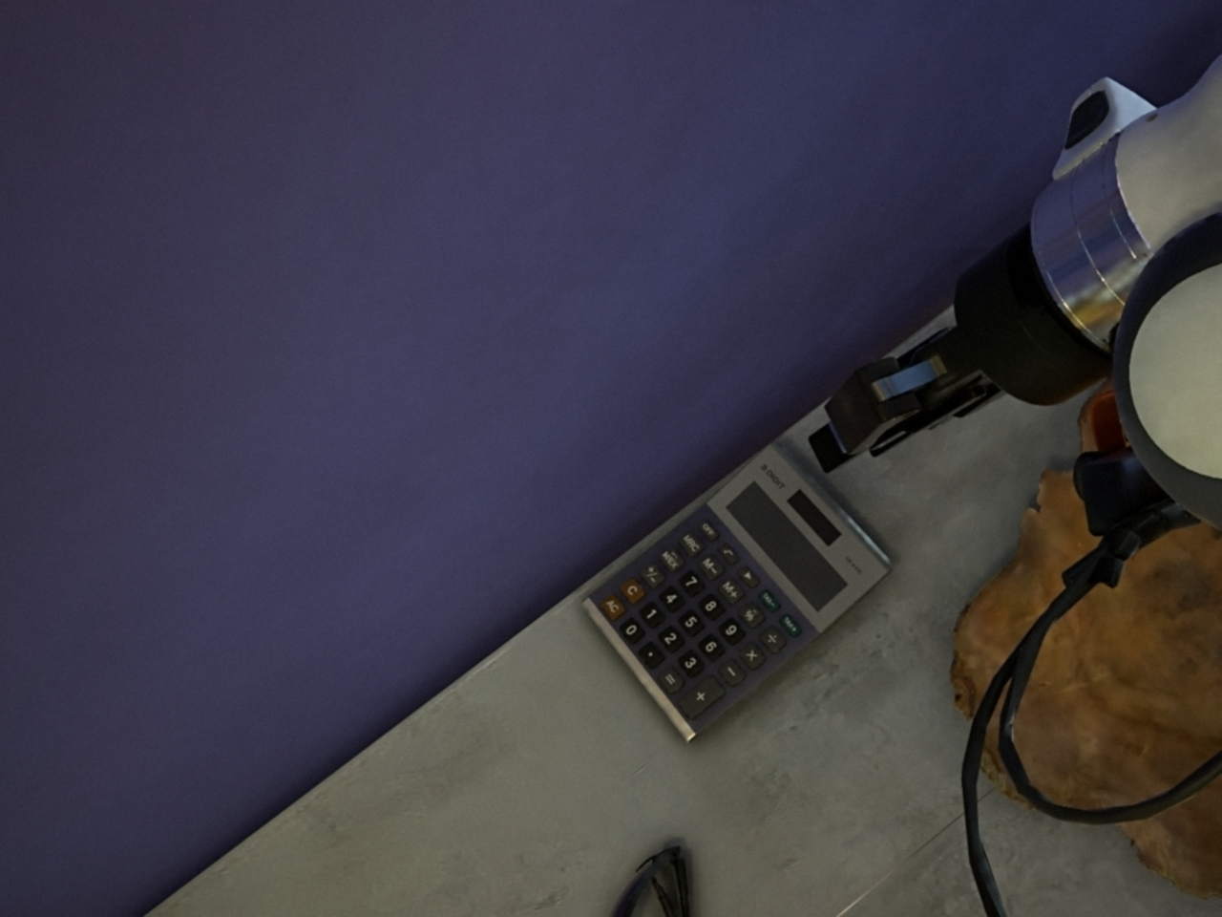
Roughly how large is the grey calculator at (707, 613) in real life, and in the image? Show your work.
Physical span ≈ 14.1 cm
Edge pixels: (635, 674), (837, 504)
Span in pixels = sqrt((837 - 635)^2 + (674 - 504)^2) = 264 px
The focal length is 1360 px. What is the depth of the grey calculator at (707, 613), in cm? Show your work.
Depth = focal length * physical span / span in pixels = 1360 * 14.1 / 264 = 72.6 cm
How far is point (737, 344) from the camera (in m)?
0.72
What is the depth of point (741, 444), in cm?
81.8
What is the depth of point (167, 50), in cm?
38.1
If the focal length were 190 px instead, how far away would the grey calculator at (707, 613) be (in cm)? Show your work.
Depth = focal length * physical span / span in pixels = 190 * 14.1 / 264 = 10.1 cm
